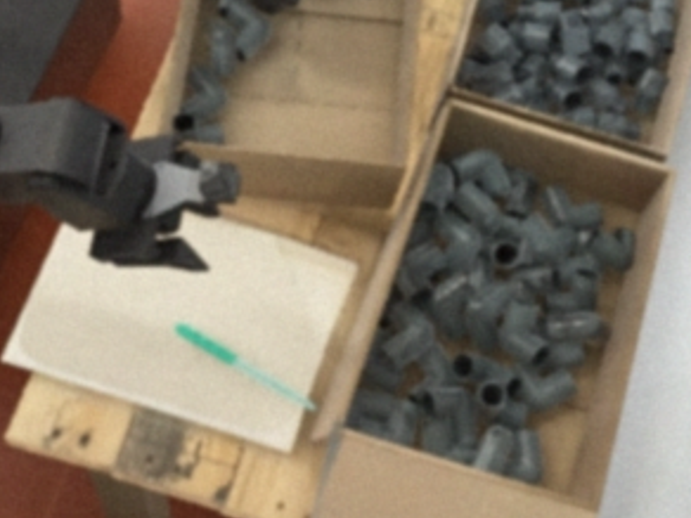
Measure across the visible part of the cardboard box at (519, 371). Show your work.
True span ≈ 24.0 cm
Edges: (355, 320), (624, 404)
Apparent span = √((624 − 355)² + (404 − 320)²) = 282 px
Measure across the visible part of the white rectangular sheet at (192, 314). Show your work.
True span ≈ 27.0 cm
Edges: (42, 266), (323, 357)
Apparent span = √((323 − 42)² + (357 − 266)²) = 295 px
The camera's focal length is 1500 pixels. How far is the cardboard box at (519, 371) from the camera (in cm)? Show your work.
Depth = focal length × true span ÷ apparent span = 1500 × 24.0 ÷ 282 = 127.7 cm
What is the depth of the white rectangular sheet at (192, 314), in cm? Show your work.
Depth = focal length × true span ÷ apparent span = 1500 × 27.0 ÷ 295 = 137.3 cm
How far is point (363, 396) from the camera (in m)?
1.317
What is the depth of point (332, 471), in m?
1.205
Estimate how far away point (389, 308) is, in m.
1.357
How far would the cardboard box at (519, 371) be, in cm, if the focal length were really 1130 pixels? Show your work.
Depth = focal length × true span ÷ apparent span = 1130 × 24.0 ÷ 282 = 96.2 cm
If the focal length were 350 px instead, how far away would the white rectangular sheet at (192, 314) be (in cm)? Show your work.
Depth = focal length × true span ÷ apparent span = 350 × 27.0 ÷ 295 = 32.0 cm
